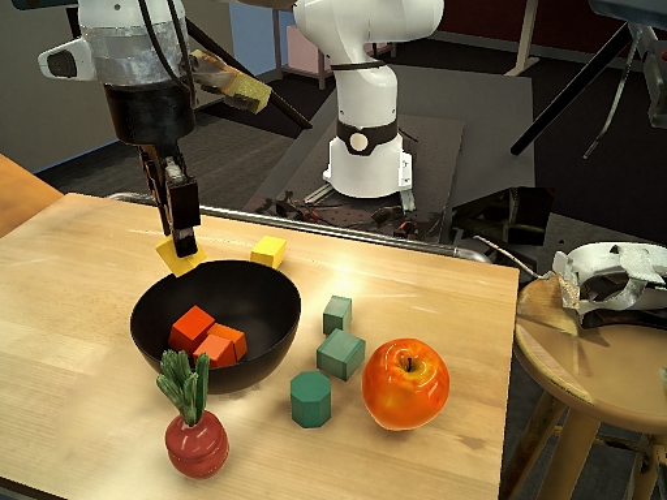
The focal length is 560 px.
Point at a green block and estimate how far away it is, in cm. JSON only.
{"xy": [318, 399], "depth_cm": 50.9}
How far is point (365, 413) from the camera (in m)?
0.542
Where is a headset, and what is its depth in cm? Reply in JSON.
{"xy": [629, 284], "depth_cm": 62.7}
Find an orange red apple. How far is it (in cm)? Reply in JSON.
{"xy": [414, 384], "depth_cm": 46.9}
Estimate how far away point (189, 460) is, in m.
0.456
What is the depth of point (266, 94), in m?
0.512
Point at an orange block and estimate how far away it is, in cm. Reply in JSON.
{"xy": [214, 330], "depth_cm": 59.5}
